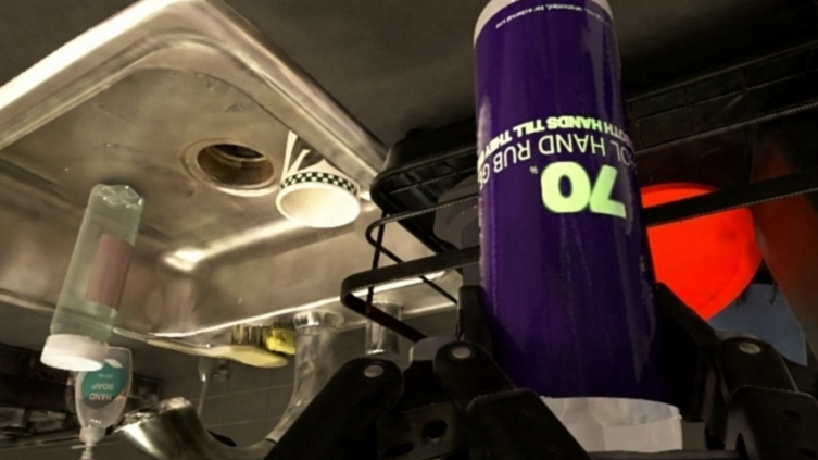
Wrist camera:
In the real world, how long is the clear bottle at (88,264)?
Somewhere around 213mm.
